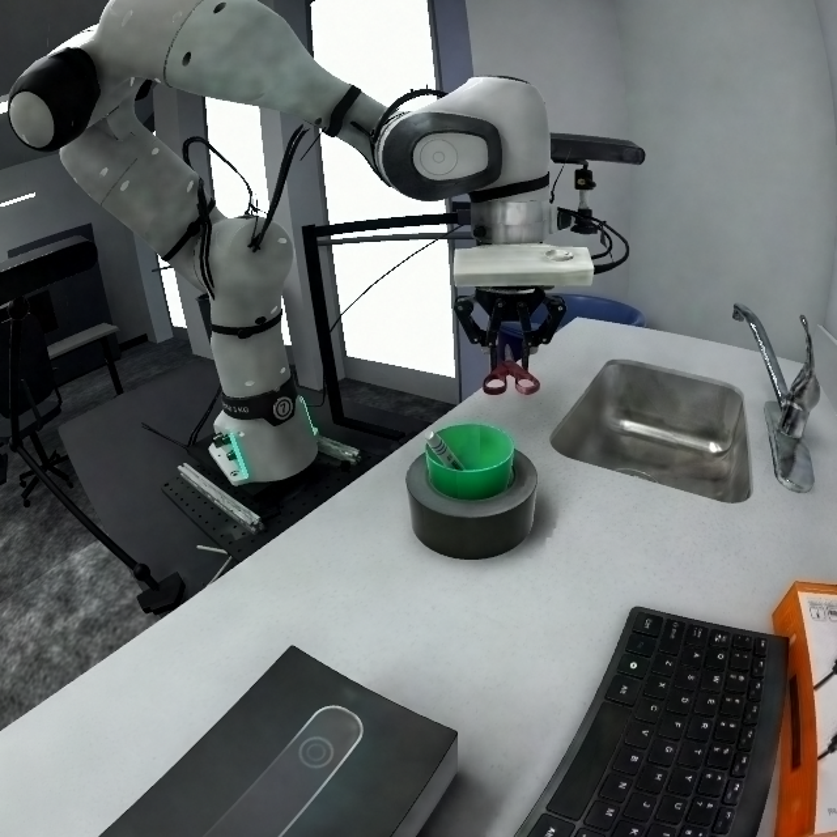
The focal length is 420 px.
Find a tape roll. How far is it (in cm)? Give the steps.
Position in the image: (453, 535)
Edge pixels: (409, 508), (534, 502)
Apparent size = √((534 - 409)² + (508 - 502)²) = 125 px
Physical size ≈ 10.8 cm
Depth = focal length · physical size / apparent size = 420 · 10.8 / 125 = 36.3 cm
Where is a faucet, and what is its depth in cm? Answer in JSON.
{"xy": [803, 395], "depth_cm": 37.2}
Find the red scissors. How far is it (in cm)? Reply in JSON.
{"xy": [510, 364], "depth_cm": 53.6}
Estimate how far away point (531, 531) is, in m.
0.365
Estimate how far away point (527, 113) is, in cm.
30.7
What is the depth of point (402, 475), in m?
0.461
